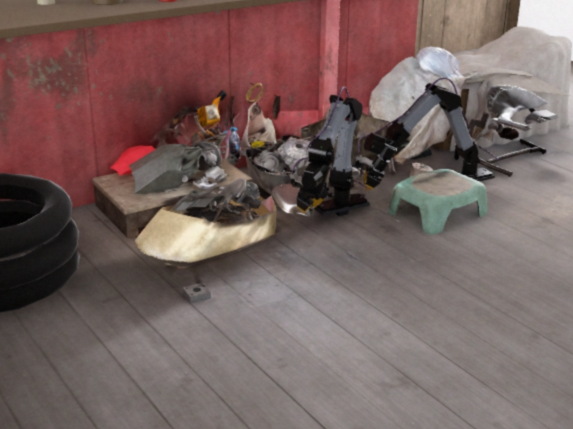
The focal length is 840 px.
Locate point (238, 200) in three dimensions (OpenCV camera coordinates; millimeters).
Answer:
(-174, -51, 3057)

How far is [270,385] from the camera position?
2295 mm

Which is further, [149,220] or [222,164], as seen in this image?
[222,164]

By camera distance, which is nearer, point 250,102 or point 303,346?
point 303,346

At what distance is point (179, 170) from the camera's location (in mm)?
3161

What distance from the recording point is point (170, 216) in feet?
9.863

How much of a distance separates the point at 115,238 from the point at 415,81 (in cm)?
154.7

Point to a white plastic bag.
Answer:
[440, 60]

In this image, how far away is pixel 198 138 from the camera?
348.6cm

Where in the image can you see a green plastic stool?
(446, 196)

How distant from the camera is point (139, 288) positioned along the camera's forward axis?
9.049ft

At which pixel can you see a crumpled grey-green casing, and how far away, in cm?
[153,173], 313.8 cm

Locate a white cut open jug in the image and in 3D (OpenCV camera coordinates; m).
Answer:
[268, 131], at (-0.078, -0.360, 3.661)

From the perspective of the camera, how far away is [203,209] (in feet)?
10.165

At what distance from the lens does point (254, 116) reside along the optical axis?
3.609m

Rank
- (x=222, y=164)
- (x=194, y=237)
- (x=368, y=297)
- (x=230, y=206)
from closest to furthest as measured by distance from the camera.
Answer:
(x=368, y=297), (x=194, y=237), (x=230, y=206), (x=222, y=164)

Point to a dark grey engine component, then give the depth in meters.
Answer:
(249, 194), 3.079 meters

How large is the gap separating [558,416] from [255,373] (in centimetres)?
81.4

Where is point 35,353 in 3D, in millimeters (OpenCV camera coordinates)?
(-721, 399, 2422)

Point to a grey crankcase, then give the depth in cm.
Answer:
[204,200], 301.6 cm

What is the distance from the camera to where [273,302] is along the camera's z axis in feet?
8.812

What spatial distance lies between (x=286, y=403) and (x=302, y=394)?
0.190 feet

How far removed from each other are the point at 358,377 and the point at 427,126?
5.393 ft
